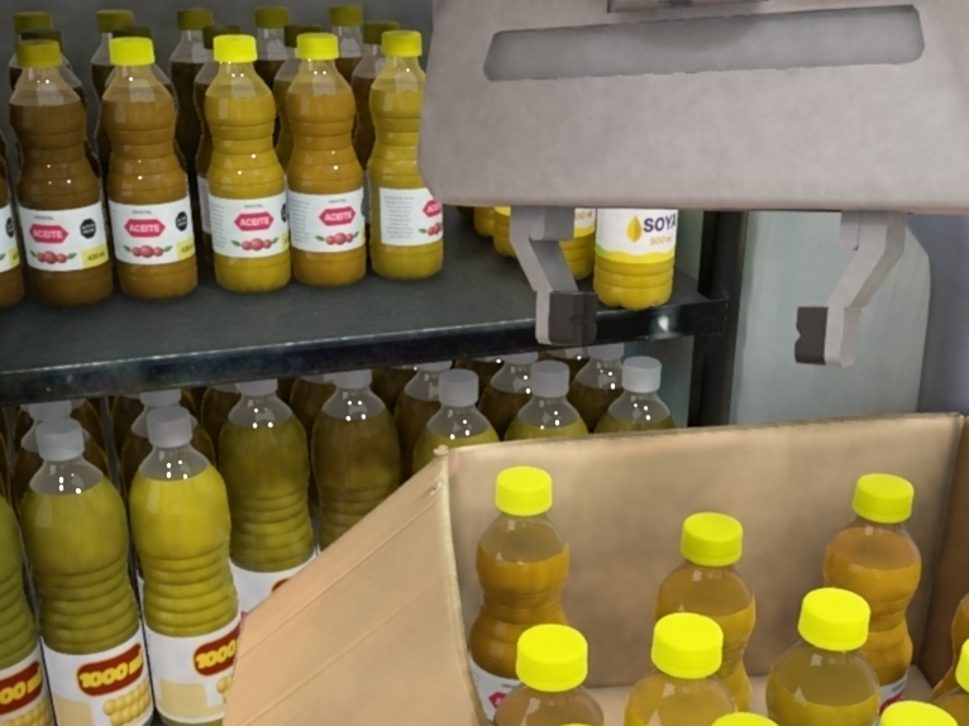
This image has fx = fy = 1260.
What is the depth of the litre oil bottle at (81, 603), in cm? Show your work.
True size ≈ 7.4 cm
Endpoints: (39, 611), (133, 595)
Apparent size = √((133 − 39)² + (611 − 595)²) = 95 px
Distance from the camera = focal length × true size / apparent size = 1260 × 7.4 / 95 = 98.1 cm
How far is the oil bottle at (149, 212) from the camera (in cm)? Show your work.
True size ≈ 17.7 cm
Endpoints: (134, 65), (159, 299)
Apparent size = √((159 − 134)² + (299 − 65)²) = 235 px
Distance from the camera = focal length × true size / apparent size = 1260 × 17.7 / 235 = 94.9 cm
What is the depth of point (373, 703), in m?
0.606
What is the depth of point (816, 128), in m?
0.363
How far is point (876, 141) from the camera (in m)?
0.355
